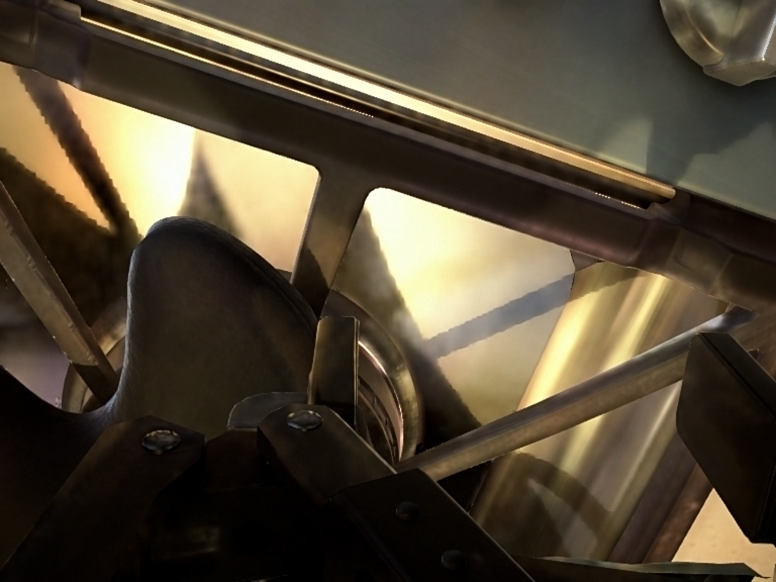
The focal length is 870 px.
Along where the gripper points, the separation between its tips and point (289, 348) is 3 cm.
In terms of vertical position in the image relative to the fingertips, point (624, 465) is further down.
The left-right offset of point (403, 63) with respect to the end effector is 2 cm left.
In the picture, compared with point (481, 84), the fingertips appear lower.
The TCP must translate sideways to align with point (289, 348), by 5 cm left.
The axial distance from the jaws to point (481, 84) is 8 cm.
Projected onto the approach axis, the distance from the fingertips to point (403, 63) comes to 8 cm.
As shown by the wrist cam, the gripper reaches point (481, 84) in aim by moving up.
